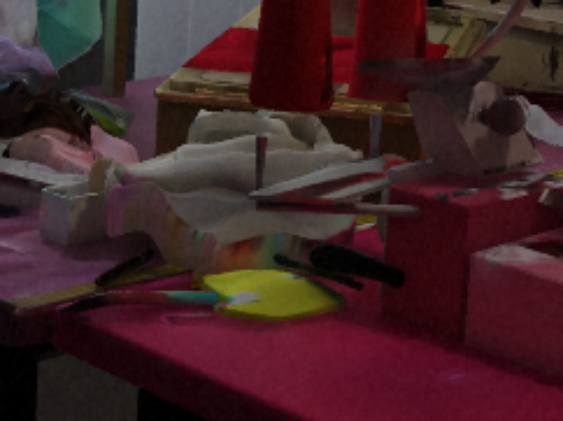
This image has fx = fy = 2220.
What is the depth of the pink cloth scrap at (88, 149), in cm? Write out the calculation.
Physical size ≈ 9.3 cm
Edges: (21, 160), (127, 144)
Size in the image = sqrt((127 - 21)^2 + (160 - 144)^2) = 107 px
Distance from the camera = focal length * physical size / size in the image = 2220 * 9.3 / 107 = 193.0 cm
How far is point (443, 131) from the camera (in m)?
1.52
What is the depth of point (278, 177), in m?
1.64
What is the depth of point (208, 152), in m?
1.72
